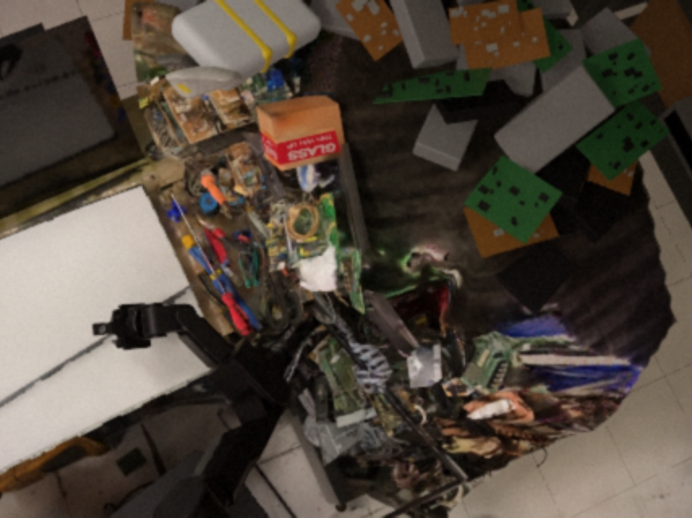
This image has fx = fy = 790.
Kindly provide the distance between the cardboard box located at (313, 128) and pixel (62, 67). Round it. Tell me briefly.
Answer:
Roughly 0.6 metres.
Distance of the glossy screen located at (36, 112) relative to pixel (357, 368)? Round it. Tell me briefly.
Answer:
Around 1.0 metres.
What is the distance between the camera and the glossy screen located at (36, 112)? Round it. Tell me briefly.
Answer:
Around 1.8 metres.
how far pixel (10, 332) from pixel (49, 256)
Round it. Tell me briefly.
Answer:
~0.2 metres
